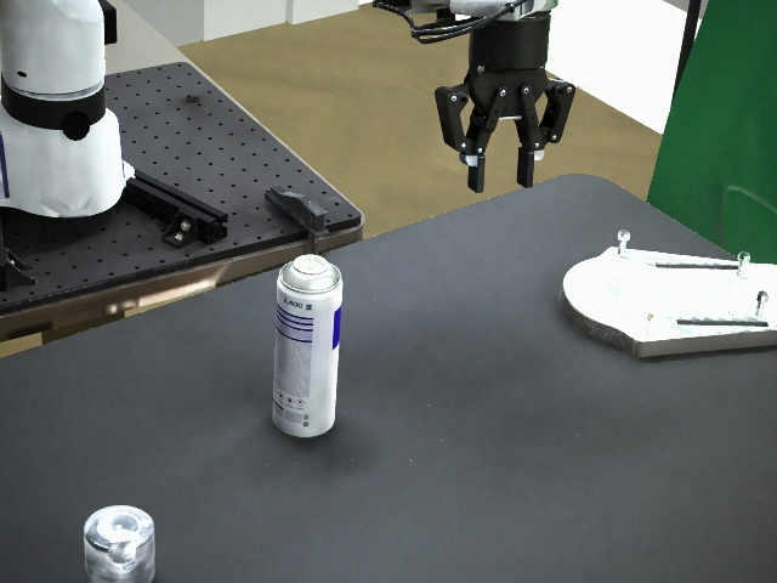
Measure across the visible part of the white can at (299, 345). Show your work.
Real span ≈ 5.9 cm
Opposite edges: (275, 345), (338, 347)
Apparent span = √((338 - 275)² + (347 - 345)²) = 63 px
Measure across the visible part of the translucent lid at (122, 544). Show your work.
Real span ≈ 5.7 cm
Opposite edges: (84, 544), (154, 544)
Apparent span = 154 - 84 = 70 px
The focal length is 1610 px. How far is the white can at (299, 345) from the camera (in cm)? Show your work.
Depth = focal length · real span / apparent span = 1610 · 5.9 / 63 = 150.8 cm
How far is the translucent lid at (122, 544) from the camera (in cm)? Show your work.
Depth = focal length · real span / apparent span = 1610 · 5.7 / 70 = 131.1 cm
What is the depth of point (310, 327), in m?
1.471
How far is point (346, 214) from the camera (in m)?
1.875
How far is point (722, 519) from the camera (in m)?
1.484
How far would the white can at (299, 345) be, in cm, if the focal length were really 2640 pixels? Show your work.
Depth = focal length · real span / apparent span = 2640 · 5.9 / 63 = 247.2 cm
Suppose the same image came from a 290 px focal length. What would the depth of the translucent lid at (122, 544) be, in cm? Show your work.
Depth = focal length · real span / apparent span = 290 · 5.7 / 70 = 23.6 cm
